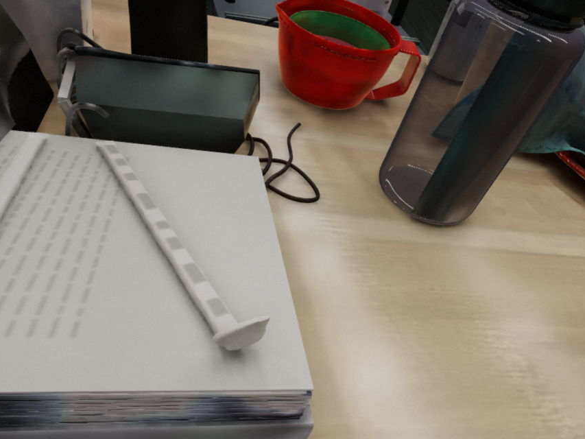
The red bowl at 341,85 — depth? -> 48.0 cm.
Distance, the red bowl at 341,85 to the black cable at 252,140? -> 12.7 cm.
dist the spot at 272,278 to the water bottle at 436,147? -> 19.4 cm.
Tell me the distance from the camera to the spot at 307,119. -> 48.8 cm.
